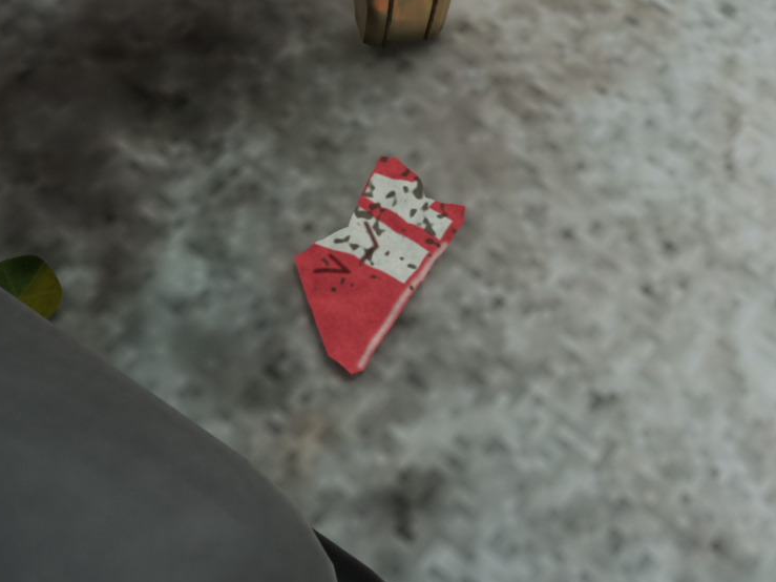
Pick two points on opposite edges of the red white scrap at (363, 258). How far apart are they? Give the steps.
Real size: about 3.9 cm
Endpoints: (329, 235), (413, 292)
Size in the image = sqrt((413 - 329)^2 + (292 - 235)^2) = 102 px
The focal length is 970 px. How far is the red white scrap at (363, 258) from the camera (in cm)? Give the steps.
Distance from the camera = focal length * real size / size in the image = 970 * 3.9 / 102 = 37.1 cm
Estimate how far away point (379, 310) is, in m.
0.346
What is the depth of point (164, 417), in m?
0.154
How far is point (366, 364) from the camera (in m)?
0.337
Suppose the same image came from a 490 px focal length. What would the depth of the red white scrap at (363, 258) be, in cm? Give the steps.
Distance from the camera = focal length * real size / size in the image = 490 * 3.9 / 102 = 18.7 cm
